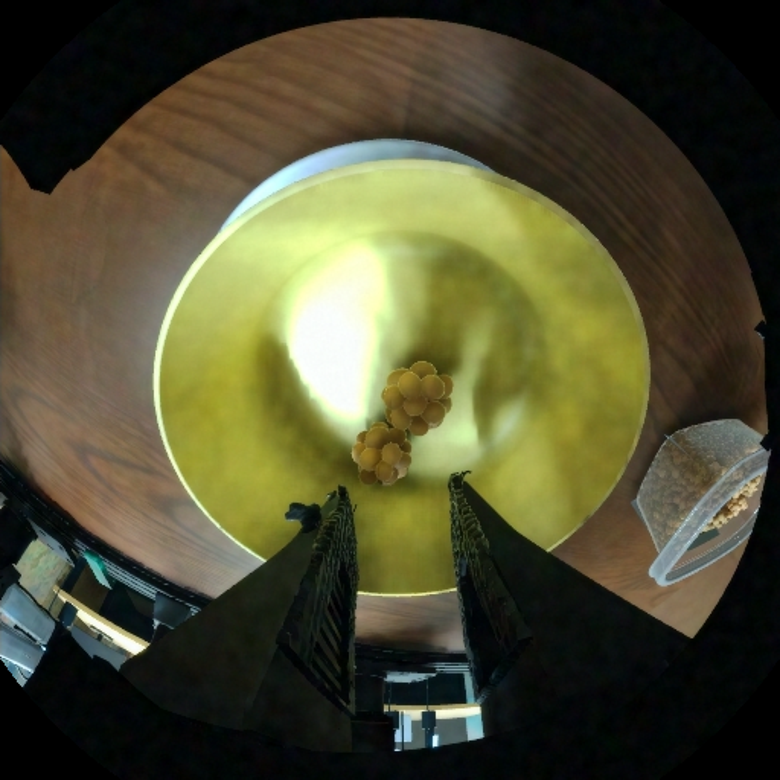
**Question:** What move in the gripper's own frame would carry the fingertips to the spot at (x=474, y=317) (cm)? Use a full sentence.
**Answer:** In the end effector's own frame, reaching the spot at (x=474, y=317) takes a move of 2.3 centimetres right, 5.4 centimetres up and 2.3 centimetres forward.

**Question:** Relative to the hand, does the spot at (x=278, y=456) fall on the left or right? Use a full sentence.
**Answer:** To bring the tool in line with the spot at (x=278, y=456), nudge it left.

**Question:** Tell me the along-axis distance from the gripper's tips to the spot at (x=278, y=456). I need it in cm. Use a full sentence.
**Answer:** The forward distance from the fingertips along the gripper's pointing direction to the spot at (x=278, y=456) is 1.5 centimetres.

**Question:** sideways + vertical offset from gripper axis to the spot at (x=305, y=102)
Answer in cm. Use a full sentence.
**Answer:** To center the spot at (x=305, y=102) on the tool axis, the gripper moves 3.7 centimetres left and 14.1 centimetres up.

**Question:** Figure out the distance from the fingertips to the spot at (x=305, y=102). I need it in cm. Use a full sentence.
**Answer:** From the end effector fingertips to the spot at (x=305, y=102) it is 15.8 centimetres.

